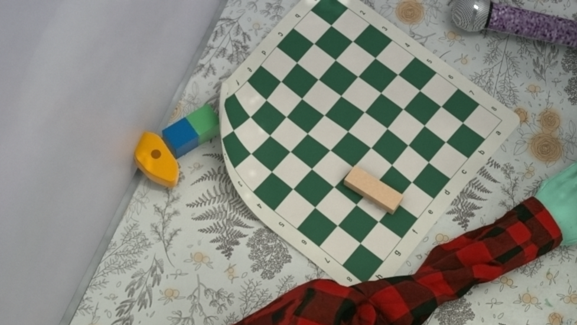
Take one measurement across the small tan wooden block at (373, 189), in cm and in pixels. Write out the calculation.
True size ≈ 7.6 cm
Edge pixels: (348, 174), (398, 205)
Apparent size = √((398 − 348)² + (205 − 174)²) = 59 px
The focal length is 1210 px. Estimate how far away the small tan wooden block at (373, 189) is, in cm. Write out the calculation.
Depth = focal length × true size / apparent size = 1210 × 7.6 / 59 = 155.9 cm
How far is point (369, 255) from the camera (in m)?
1.527
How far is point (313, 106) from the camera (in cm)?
160.0
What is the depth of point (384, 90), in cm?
161.6
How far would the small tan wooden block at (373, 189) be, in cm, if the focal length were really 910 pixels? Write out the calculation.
Depth = focal length × true size / apparent size = 910 × 7.6 / 59 = 117.2 cm
